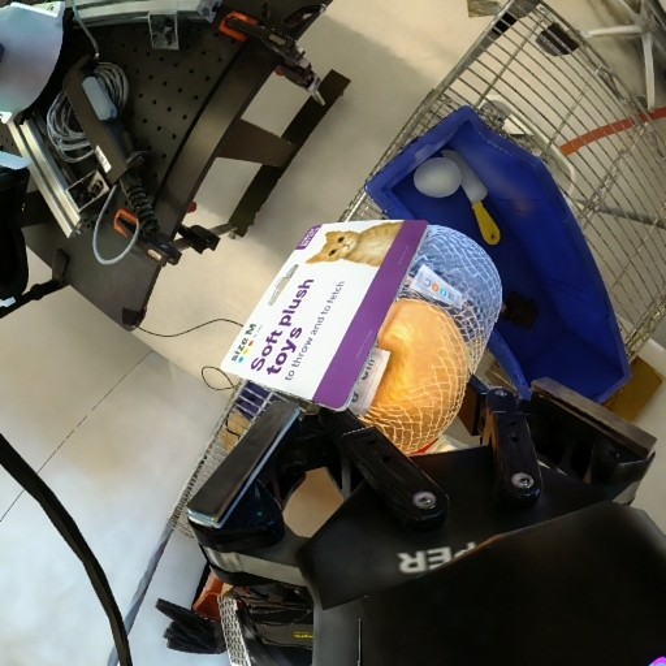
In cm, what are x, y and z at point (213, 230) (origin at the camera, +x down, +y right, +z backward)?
(-16.0, -18.6, -47.5)

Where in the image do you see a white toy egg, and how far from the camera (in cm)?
(429, 174), 30.2 cm

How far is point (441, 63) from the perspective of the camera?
2.550 ft

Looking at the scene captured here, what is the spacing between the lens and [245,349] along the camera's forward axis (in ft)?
0.500

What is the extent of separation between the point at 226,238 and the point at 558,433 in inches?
45.77

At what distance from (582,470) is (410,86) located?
1133 millimetres

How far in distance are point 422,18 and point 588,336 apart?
3.641ft

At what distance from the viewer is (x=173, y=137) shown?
0.297 meters

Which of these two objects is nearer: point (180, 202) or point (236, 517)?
point (236, 517)

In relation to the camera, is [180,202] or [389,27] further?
[389,27]

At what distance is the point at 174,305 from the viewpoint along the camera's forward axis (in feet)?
4.034

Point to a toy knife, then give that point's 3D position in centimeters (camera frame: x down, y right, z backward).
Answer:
(484, 223), at (-13.0, 17.9, -34.5)

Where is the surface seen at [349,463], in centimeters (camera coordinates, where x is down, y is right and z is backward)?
(3.9, 0.5, -9.3)

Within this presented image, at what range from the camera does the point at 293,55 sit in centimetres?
23.6

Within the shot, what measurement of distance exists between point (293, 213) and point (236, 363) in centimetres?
99.5

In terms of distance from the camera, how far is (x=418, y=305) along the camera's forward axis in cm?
12.4

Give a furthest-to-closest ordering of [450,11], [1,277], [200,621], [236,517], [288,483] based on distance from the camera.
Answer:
[450,11], [200,621], [1,277], [288,483], [236,517]

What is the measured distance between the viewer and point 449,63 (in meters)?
0.774

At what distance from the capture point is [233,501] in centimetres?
7.0
